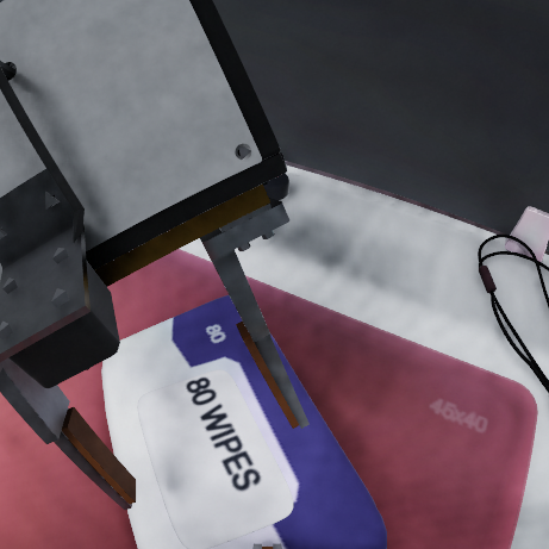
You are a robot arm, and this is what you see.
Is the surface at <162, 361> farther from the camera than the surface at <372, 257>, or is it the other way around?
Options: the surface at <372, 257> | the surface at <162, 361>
the surface at <372, 257>
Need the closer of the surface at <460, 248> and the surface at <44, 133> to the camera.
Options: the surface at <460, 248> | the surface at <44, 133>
the surface at <44, 133>
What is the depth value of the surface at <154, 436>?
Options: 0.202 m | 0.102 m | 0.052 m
0.202 m
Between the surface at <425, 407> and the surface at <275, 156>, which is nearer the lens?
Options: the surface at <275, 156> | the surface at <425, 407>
the surface at <275, 156>
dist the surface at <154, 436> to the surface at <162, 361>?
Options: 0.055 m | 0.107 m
0.055 m
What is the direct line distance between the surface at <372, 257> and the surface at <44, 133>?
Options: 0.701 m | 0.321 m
0.321 m
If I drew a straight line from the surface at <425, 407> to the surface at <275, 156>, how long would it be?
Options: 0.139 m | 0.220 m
0.220 m
